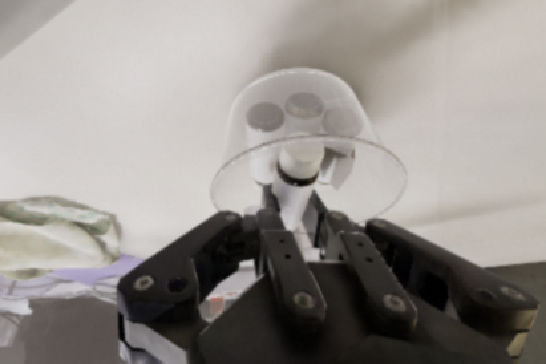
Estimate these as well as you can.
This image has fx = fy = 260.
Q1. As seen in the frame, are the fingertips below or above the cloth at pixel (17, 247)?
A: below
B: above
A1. B

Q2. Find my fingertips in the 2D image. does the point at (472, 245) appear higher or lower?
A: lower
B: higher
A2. A

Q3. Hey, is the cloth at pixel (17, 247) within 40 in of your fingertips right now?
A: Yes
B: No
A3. A

